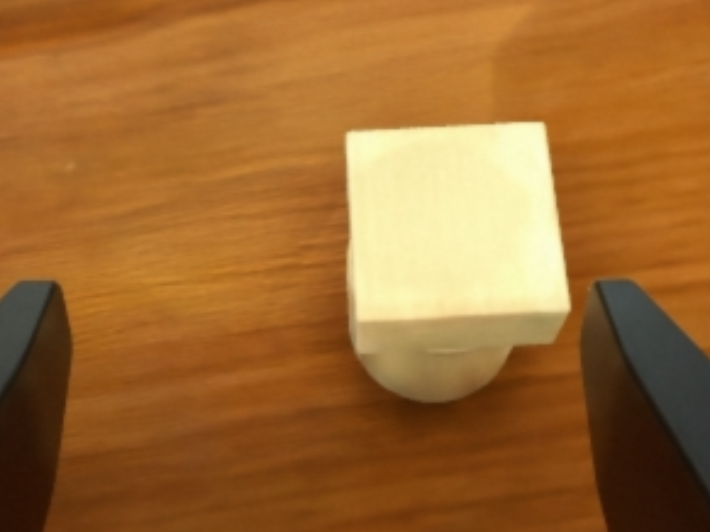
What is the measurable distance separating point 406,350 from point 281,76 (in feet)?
0.250

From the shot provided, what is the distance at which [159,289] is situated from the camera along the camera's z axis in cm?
20.1

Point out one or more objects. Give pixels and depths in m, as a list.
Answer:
- wooden block (479,203): 0.157 m

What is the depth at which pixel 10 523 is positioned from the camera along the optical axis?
0.333 ft

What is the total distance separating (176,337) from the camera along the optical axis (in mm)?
197

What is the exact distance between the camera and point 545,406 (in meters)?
0.193

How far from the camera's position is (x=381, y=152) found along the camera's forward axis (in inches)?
6.29

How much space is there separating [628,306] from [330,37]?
0.126 meters

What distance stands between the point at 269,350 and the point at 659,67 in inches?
3.71

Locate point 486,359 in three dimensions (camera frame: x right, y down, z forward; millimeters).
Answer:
(21, 15, 176)

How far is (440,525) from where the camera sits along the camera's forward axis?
0.185 m

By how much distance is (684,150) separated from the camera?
211 millimetres

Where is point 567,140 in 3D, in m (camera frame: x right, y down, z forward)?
(0.040, -0.024, 0.212)

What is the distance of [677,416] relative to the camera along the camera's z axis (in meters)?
0.095

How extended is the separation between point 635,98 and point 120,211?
3.95 inches
